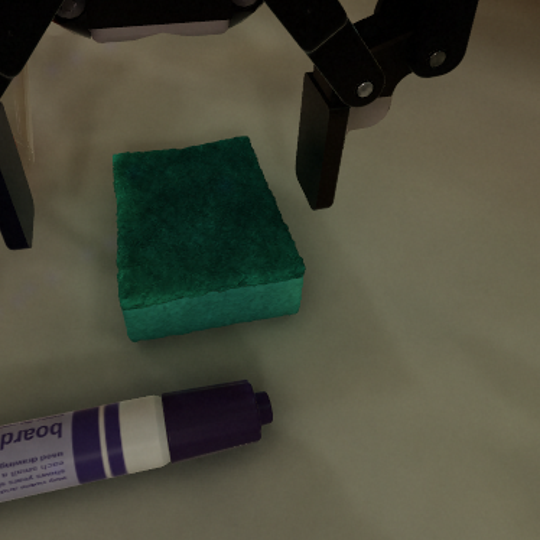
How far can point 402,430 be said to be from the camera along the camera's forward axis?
154 millimetres

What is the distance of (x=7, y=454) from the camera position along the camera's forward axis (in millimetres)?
121

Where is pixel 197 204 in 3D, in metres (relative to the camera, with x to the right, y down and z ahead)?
(-0.027, -0.024, 0.180)

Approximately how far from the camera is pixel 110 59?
292 millimetres

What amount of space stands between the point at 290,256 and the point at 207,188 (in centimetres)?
4.5

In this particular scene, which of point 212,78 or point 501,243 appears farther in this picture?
point 212,78

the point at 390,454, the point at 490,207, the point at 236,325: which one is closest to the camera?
the point at 390,454

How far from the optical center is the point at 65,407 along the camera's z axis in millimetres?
149

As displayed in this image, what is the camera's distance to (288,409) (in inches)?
6.11

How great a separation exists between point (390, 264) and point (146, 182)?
0.097 meters

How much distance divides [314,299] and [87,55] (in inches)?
8.71

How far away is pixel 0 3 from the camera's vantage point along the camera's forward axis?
3.39 inches

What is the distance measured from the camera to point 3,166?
0.122 m

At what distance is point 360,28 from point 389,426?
112mm

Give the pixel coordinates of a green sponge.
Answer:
[201, 218]

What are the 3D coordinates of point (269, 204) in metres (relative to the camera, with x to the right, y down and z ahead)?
(-0.001, -0.024, 0.180)

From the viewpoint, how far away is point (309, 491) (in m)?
0.141
